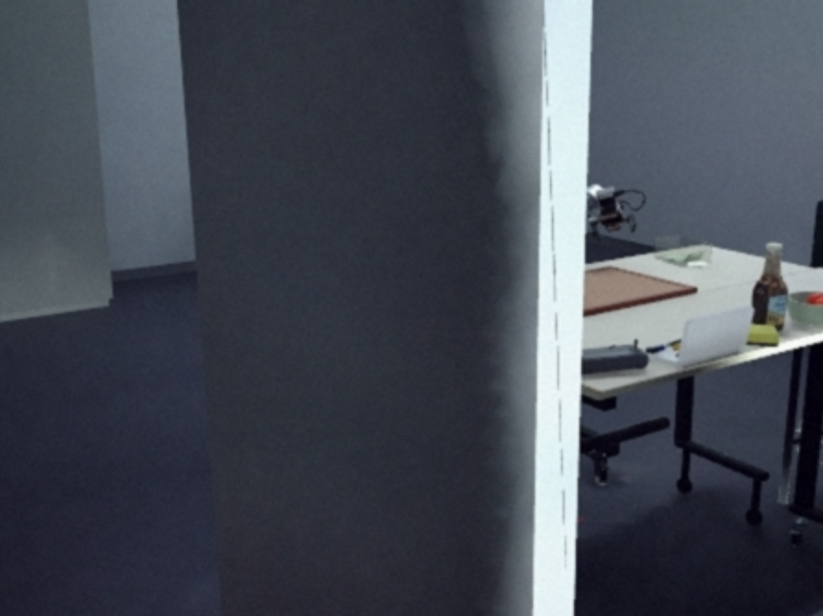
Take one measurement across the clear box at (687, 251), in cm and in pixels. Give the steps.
Actual size ≈ 16.5 cm
Opposite edges: (653, 251), (711, 251)
Size in the image = 711 - 653 = 58 px
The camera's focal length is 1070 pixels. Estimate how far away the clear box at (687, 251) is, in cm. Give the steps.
Depth = focal length * actual size / size in the image = 1070 * 16.5 / 58 = 304.4 cm
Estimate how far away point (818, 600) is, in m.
2.743
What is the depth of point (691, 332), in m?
2.059
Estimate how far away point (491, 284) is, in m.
1.809
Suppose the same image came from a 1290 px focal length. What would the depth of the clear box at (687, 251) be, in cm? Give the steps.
Depth = focal length * actual size / size in the image = 1290 * 16.5 / 58 = 367.0 cm
